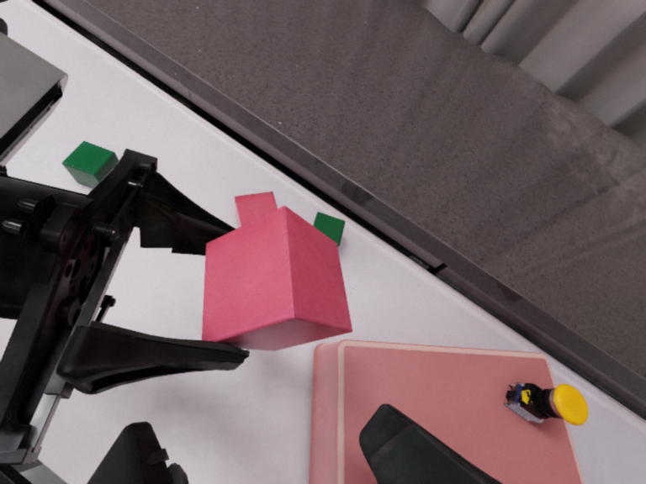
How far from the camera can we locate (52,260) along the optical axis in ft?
0.395

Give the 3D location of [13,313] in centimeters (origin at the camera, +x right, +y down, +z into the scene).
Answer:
(-13.2, 3.1, 12.7)

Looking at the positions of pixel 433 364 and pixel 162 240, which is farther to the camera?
pixel 433 364

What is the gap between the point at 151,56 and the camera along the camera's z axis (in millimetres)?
520

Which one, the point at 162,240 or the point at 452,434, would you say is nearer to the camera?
the point at 162,240

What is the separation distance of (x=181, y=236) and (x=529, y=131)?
0.757 m

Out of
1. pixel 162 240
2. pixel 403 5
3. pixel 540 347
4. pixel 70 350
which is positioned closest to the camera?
pixel 70 350

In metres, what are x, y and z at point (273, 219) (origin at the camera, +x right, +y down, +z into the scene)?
(-0.026, -0.012, 0.158)

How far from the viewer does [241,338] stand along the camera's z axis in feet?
0.491

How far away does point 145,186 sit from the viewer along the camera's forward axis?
0.160m

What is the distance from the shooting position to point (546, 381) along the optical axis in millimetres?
390

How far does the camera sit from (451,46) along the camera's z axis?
2.439 feet

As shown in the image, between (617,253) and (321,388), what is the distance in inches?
23.18

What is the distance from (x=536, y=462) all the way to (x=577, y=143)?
0.676m

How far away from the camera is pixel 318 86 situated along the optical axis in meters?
0.555

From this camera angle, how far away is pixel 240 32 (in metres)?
0.573

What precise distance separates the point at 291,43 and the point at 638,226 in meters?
0.782

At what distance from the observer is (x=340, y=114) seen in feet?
1.757

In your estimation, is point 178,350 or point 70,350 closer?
point 70,350

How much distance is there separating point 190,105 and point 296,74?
0.226m

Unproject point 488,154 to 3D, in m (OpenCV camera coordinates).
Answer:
(0.324, -0.172, 0.586)

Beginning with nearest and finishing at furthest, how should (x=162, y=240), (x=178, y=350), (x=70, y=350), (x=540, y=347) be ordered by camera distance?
(x=70, y=350), (x=178, y=350), (x=162, y=240), (x=540, y=347)

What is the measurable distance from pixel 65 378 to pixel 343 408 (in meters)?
0.275
